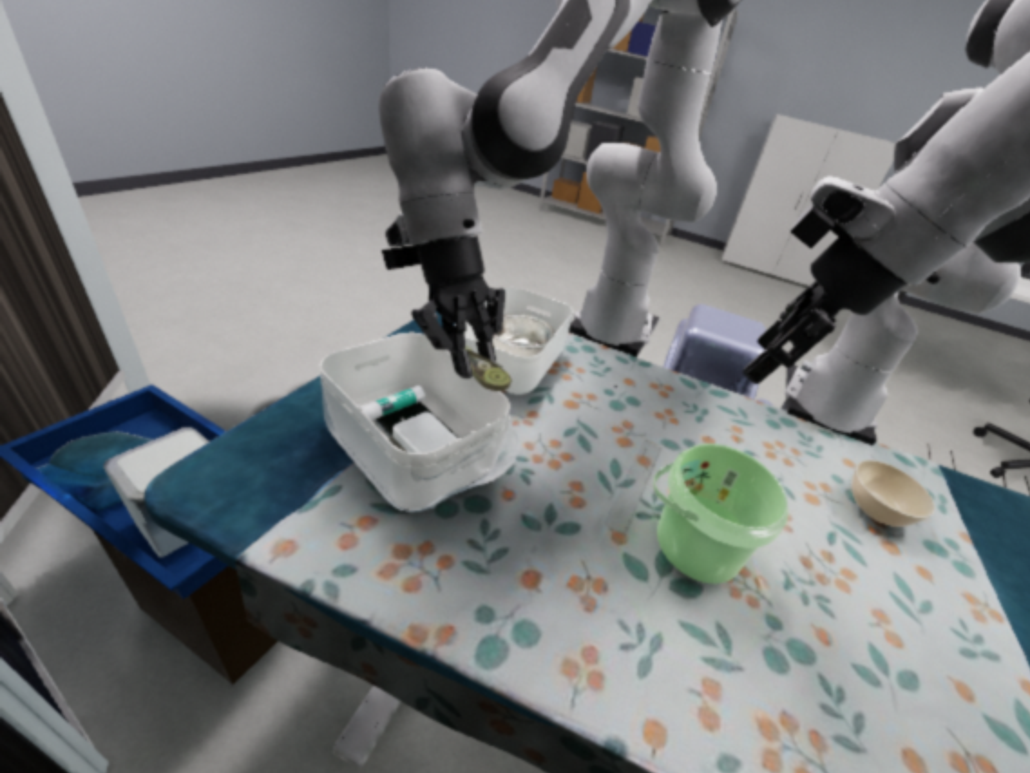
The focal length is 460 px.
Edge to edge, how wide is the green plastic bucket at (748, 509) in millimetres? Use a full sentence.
The estimated width of the green plastic bucket at (748, 509) is 174 millimeters.
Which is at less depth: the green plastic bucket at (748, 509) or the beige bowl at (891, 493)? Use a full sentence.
Depth-wise, of the green plastic bucket at (748, 509) and the beige bowl at (891, 493), the nearer is the green plastic bucket.
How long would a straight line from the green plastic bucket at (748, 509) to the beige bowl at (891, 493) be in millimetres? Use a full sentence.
Between the green plastic bucket at (748, 509) and the beige bowl at (891, 493), the distance is 331 millimeters.
